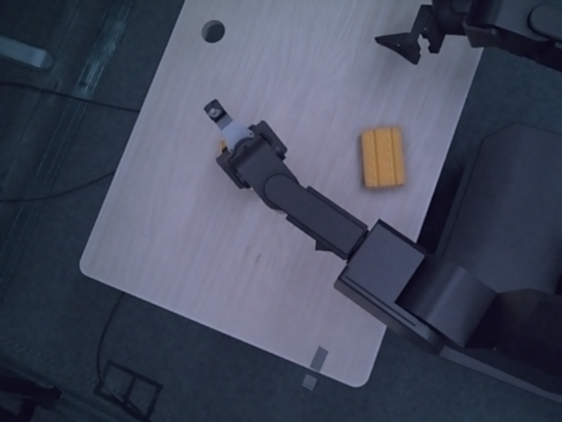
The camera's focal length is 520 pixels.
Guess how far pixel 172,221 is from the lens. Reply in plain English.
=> 101.5 centimeters.
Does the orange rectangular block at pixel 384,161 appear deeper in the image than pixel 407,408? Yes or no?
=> No
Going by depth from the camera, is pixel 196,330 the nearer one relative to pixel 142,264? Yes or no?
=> No
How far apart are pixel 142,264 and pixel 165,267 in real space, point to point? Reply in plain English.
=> It comes to 4.7 centimeters.
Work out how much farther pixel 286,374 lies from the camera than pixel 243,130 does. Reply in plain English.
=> Something like 71.6 centimeters.
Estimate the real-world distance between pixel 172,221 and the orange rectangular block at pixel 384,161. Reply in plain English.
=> 41.8 centimeters
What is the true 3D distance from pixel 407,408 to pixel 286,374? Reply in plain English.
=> roughly 35.5 centimeters
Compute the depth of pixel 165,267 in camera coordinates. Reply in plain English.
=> Close to 100.3 centimeters.
